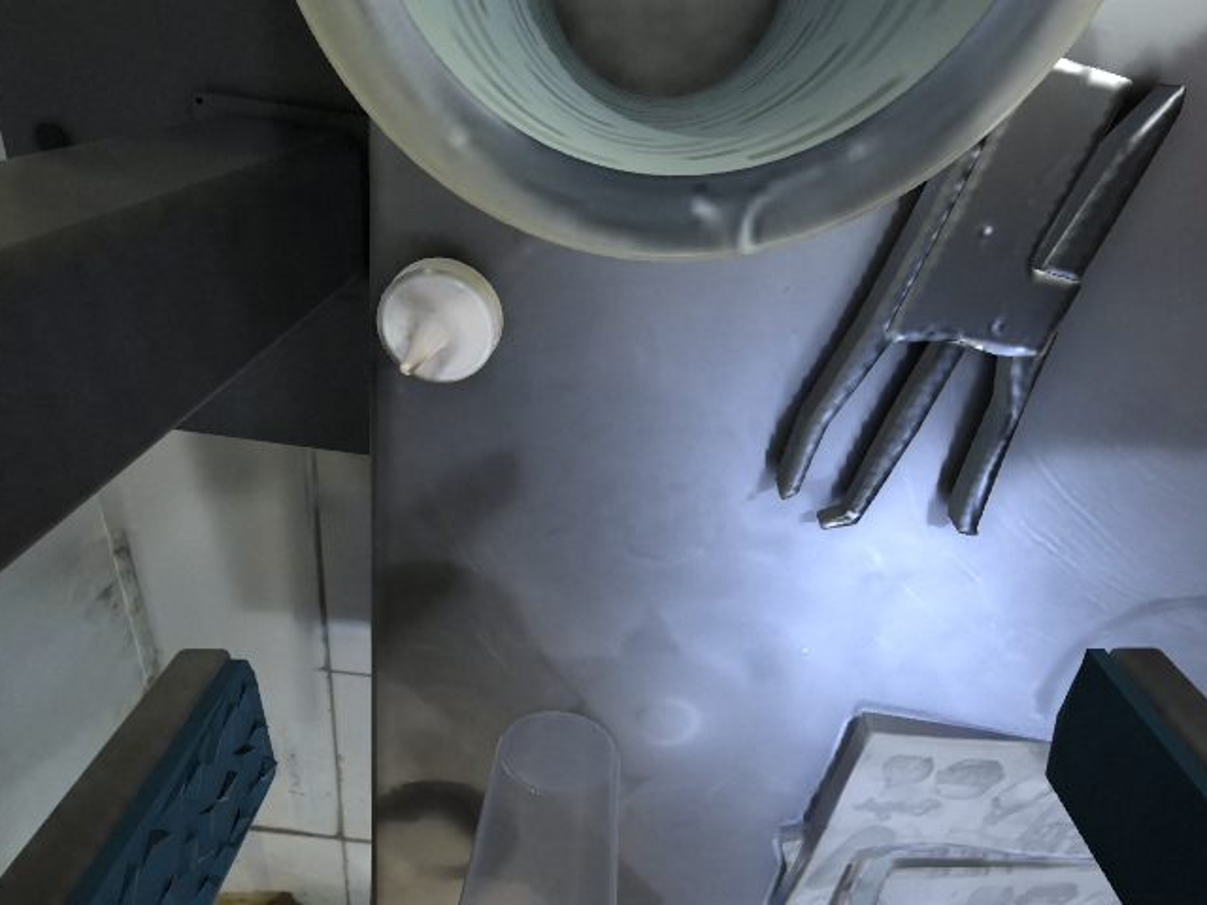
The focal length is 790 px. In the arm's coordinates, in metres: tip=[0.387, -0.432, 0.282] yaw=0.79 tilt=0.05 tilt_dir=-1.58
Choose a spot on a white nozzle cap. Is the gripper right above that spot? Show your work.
White nozzle cap: at (425, 332)
Where the gripper would land: (658, 260)
Error right in the picture ≈ -0.077 m
Error up in the picture ≈ -0.017 m
Picture right, in the arm's axes = (cos(yaw), sin(yaw)) = (cos(0.79), sin(0.79)) = (0.704, 0.710)
Picture up, in the arm's axes = (-sin(yaw), cos(yaw)) = (-0.710, 0.704)
Move = error right × picture right + error up × picture up = -0.077 × (0.704, 0.710) + (-0.017) × (-0.710, 0.704) = (-0.042, -0.067) m
New position = tip + move = (0.387, -0.432) + (-0.042, -0.067) = (0.345, -0.499) m
Distance to move = √((-0.042)² + (-0.067)²) = 0.079 m
Lined up (within 0.02 m)? 0.079 ≥ 0.02, so no
